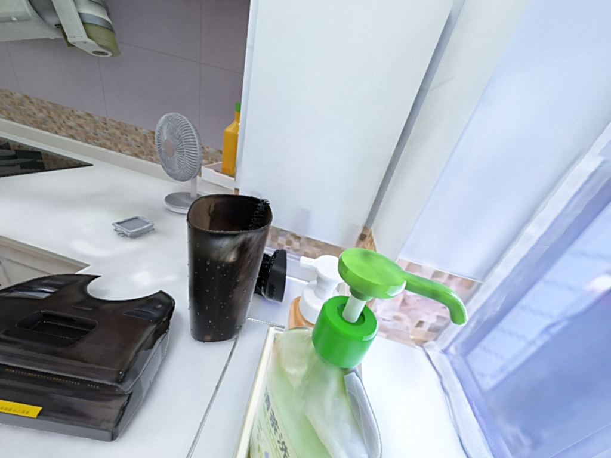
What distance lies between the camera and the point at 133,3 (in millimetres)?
780

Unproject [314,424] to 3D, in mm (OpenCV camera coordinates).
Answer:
(5, 111, 121)

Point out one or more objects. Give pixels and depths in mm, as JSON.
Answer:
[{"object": "black bottle brush", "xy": [257, 214], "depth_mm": 364}, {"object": "small gray rectangular container", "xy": [142, 227], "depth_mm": 609}]

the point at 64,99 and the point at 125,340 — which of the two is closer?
the point at 125,340

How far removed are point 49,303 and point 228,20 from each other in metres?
0.95

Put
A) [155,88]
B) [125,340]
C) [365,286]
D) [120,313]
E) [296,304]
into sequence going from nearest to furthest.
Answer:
[365,286] < [296,304] < [125,340] < [120,313] < [155,88]

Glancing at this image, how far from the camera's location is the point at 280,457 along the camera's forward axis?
0.16 metres

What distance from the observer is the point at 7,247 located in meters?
0.55

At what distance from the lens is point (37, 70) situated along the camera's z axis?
94.4 cm

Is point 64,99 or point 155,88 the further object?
point 64,99

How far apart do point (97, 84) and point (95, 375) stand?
1.23 m

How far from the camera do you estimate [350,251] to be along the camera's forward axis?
11.1cm

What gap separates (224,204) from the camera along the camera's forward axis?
14.90 inches

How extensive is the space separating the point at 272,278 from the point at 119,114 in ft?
3.62

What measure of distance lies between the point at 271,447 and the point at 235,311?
9.04 inches

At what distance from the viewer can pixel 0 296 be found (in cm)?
31.0

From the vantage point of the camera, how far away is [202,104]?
87.7 centimetres

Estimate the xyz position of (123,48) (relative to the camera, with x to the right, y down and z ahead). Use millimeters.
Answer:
(-720, -715, 846)
